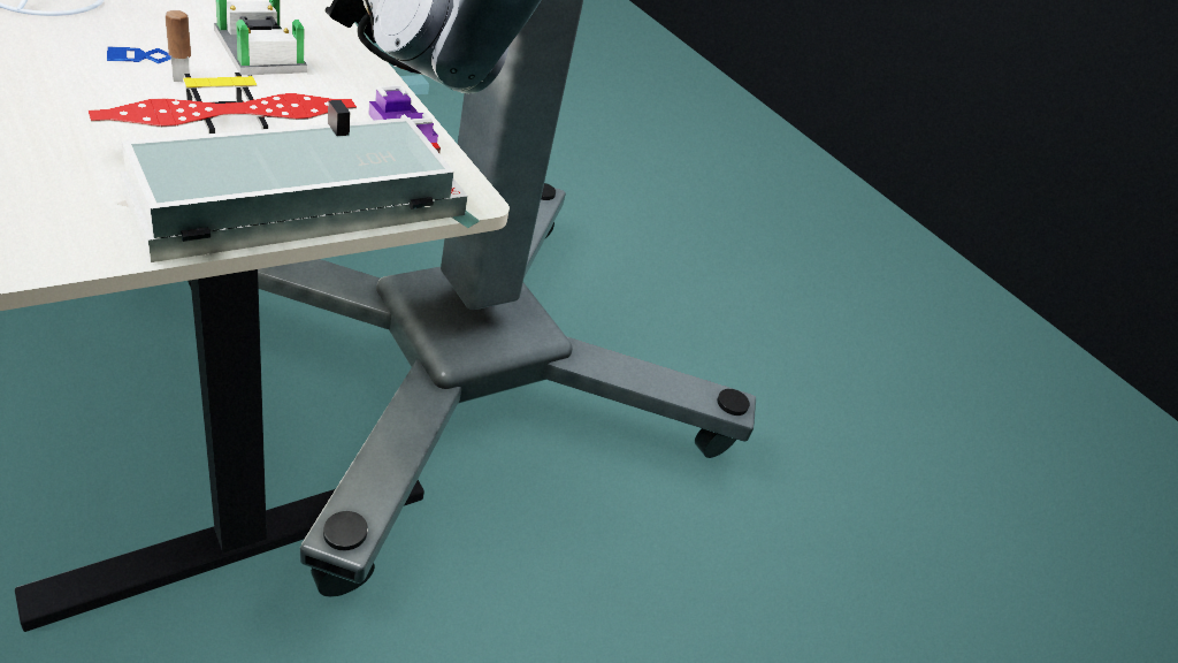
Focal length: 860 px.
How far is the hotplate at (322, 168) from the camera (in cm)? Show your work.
Actual size: about 30.9 cm
Edge pixels: (125, 199), (440, 151)
Apparent size = sqrt((440 - 125)^2 + (199 - 151)^2) = 319 px
Distance = focal length * actual size / apparent size = 860 * 30.9 / 319 = 83.3 cm
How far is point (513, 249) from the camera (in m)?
1.357
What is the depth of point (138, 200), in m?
0.806
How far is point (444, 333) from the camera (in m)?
1.428
